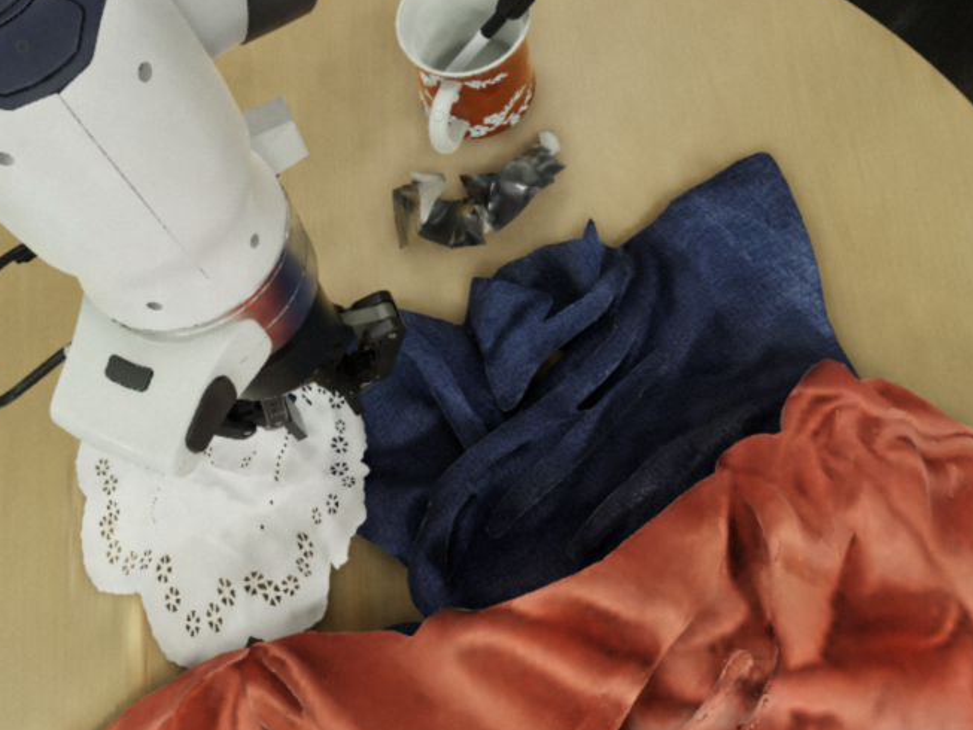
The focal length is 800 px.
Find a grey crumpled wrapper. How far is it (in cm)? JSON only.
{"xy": [429, 221], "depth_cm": 59.3}
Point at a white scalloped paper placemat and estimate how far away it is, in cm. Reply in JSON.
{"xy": [221, 538], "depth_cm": 54.6}
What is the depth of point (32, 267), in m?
0.66
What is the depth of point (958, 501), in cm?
39.0
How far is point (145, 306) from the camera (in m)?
0.29
